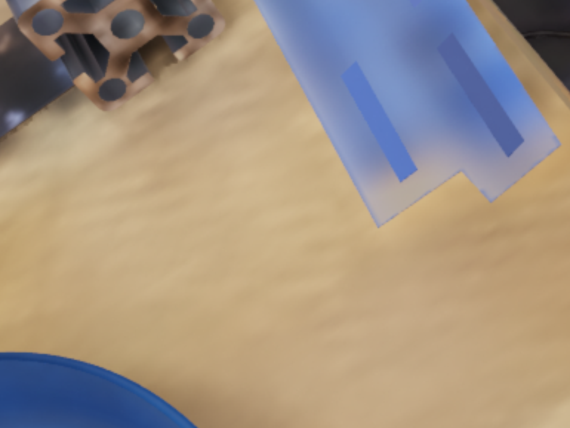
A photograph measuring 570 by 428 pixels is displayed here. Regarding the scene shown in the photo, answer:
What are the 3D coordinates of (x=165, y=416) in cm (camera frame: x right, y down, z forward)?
(-2.2, 3.8, 18.6)

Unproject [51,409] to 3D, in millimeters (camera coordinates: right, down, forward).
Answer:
(-50, 42, 216)

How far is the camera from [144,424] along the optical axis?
0.647ft

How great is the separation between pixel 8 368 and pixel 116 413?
0.087 feet

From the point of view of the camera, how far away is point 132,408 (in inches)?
7.71

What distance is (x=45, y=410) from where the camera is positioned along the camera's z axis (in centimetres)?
21.7

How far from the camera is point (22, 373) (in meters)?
0.211

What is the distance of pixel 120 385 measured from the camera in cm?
19.3

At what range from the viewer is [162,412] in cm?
18.5

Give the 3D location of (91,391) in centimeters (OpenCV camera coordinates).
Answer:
(-3.9, 3.6, 20.3)

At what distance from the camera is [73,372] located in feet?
0.662

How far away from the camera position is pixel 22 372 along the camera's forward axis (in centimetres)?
21.1

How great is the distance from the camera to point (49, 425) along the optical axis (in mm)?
220
